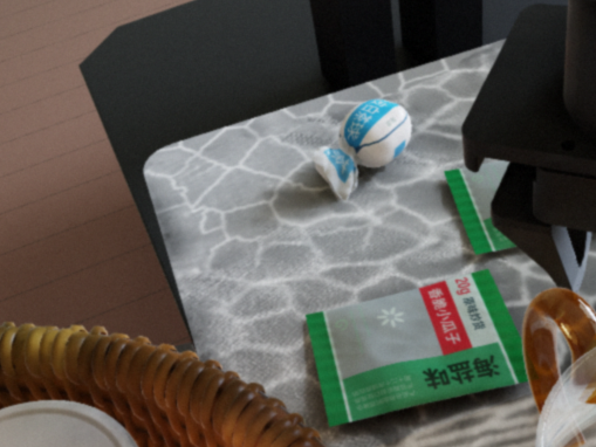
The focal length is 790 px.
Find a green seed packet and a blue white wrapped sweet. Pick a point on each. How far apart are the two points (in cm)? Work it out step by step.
Green seed packet: pixel (367, 368), depth ≈ 32.8 cm
Blue white wrapped sweet: pixel (370, 124), depth ≈ 40.2 cm
Difference in the image plane ≈ 11.9 cm
Depth difference = 40.2 - 32.8 = 7.4 cm
Distance = sqrt(difference in the image plane^2 + depth difference^2) = sqrt(11.9^2 + 7.4^2) = 14.0 cm
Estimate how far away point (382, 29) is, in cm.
73.1
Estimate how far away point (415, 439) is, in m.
0.308
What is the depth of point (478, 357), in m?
0.322
